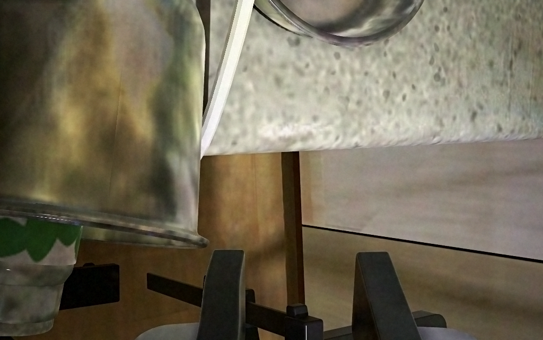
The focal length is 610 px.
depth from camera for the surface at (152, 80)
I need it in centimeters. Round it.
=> 16 cm
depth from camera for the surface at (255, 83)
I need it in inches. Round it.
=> 11 in
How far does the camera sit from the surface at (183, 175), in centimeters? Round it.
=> 17 cm
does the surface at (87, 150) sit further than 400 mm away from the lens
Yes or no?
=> no
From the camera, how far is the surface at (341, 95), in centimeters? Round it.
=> 32 cm
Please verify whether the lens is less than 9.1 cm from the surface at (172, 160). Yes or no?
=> no
